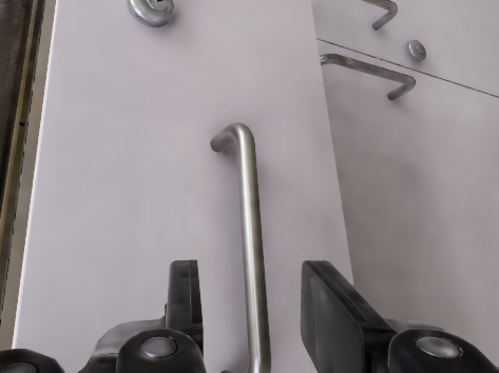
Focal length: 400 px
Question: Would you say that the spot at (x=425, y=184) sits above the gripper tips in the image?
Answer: Yes.

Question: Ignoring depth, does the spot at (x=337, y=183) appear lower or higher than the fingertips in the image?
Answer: Higher.

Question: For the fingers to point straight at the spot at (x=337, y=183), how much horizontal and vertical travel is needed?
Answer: 6.5 cm to the right; 0.7 cm up.

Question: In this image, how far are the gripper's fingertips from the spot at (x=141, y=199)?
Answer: 7.8 cm.

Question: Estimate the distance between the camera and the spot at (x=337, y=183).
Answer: 22.0 cm.

